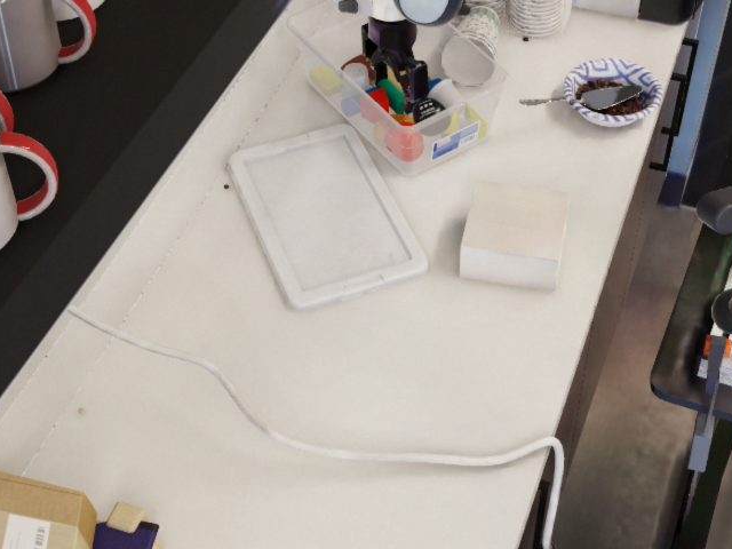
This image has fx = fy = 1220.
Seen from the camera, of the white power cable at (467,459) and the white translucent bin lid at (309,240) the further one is the white translucent bin lid.
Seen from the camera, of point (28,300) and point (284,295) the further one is point (284,295).
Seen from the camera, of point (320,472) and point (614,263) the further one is point (614,263).
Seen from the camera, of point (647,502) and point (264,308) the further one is point (647,502).
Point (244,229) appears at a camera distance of 1.76 meters.
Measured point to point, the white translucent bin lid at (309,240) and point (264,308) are 0.13 meters apart.
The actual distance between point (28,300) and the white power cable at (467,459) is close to 0.77 meters.
